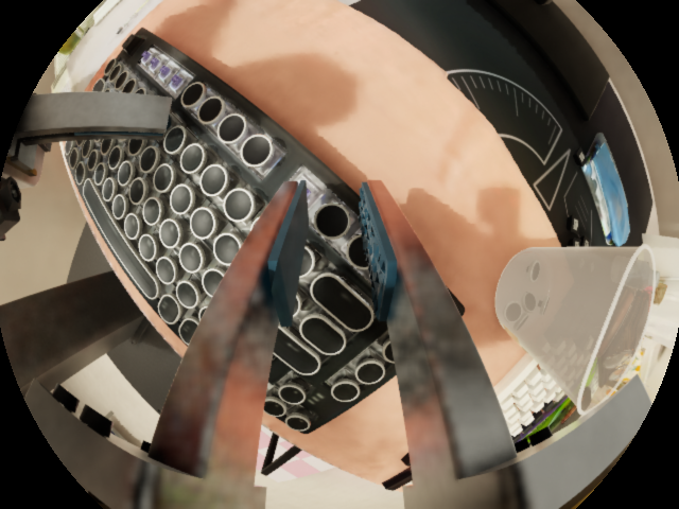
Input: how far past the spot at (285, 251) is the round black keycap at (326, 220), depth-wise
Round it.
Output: 5 centimeters
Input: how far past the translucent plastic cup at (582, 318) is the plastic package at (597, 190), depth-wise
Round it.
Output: 7 centimeters
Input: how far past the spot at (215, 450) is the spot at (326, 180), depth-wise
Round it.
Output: 9 centimeters
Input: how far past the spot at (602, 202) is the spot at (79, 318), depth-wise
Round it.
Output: 11 centimeters
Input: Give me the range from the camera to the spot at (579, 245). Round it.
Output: 14 centimeters
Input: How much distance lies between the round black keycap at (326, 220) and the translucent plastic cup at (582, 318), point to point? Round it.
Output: 13 centimeters
